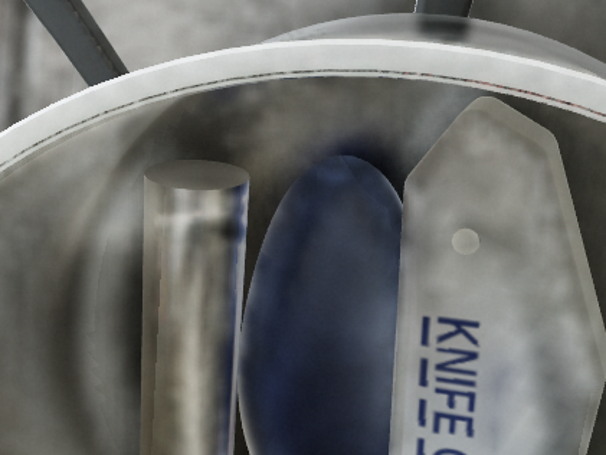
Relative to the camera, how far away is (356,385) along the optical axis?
229mm

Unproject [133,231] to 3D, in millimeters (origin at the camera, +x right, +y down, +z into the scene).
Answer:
(-39, 1, 245)

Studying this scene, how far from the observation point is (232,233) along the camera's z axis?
0.223 metres

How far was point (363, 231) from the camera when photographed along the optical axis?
8.61 inches

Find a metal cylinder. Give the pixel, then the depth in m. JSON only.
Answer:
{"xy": [200, 408], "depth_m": 0.232}

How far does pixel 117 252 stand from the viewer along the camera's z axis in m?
0.246

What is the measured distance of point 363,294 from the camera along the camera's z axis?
0.223m

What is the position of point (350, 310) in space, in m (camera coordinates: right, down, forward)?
(0.010, 0.017, 0.225)

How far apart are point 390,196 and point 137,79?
0.328ft

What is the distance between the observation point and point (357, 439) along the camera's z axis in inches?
9.18

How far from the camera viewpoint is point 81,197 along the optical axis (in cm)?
21.9

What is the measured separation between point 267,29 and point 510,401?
13.2 centimetres

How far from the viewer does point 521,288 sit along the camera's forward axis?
21.0 cm

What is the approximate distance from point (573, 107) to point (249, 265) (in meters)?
0.133
